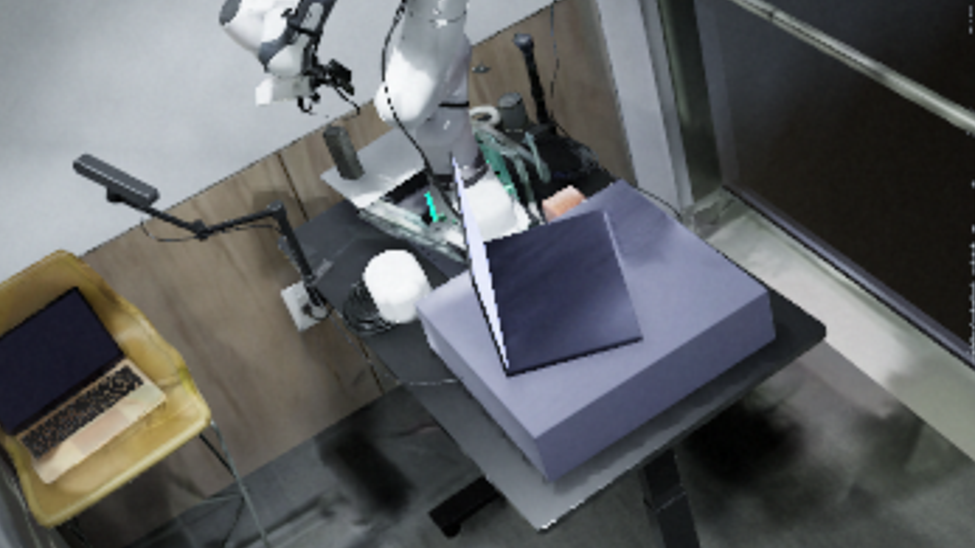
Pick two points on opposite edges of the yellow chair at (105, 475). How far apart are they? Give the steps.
Real size ≈ 41.7 cm
Opposite edges: (41, 525), (205, 400)
Size in pixels = √((205 - 41)² + (525 - 400)²) = 206 px
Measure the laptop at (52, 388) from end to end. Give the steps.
Real size ≈ 31.0 cm
Opposite edges: (0, 426), (116, 343)
Size in pixels = √((116 - 0)² + (426 - 343)²) = 143 px
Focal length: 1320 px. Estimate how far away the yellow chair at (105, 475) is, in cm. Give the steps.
Depth = focal length · real size / size in pixels = 1320 · 41.7 / 206 = 267.2 cm
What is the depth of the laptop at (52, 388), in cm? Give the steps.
Depth = focal length · real size / size in pixels = 1320 · 31.0 / 143 = 286.2 cm
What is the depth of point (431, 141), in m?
2.53
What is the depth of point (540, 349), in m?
2.24
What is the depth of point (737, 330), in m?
2.23
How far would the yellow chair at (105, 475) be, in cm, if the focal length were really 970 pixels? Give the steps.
Depth = focal length · real size / size in pixels = 970 · 41.7 / 206 = 196.4 cm
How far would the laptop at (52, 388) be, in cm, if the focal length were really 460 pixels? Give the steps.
Depth = focal length · real size / size in pixels = 460 · 31.0 / 143 = 99.7 cm
